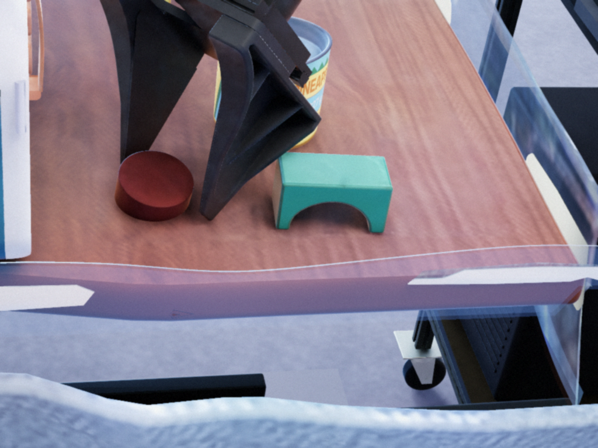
Between the spot at pixel x=373, y=49 and the green block located at x=342, y=182, which is nearer the lens? -> The green block located at x=342, y=182
Between the spot at pixel x=409, y=23 and the spot at pixel x=112, y=171, which is nearer the lens? -> The spot at pixel x=112, y=171
How much distance separates the camera from the dark red disc located at x=145, y=173? -> 653 millimeters
How far is the spot at pixel x=317, y=88 from where the picture was taken? -> 705 millimeters
How far is the spot at pixel x=260, y=261 from where the picture was taken? -> 633 millimeters
For the log: distance between the green block located at x=342, y=182 and the dark red disc located at x=145, y=173? -> 106 millimeters
In the actual world, the spot at pixel x=426, y=193 is how far from the spot at pixel x=317, y=88? -> 87 millimeters
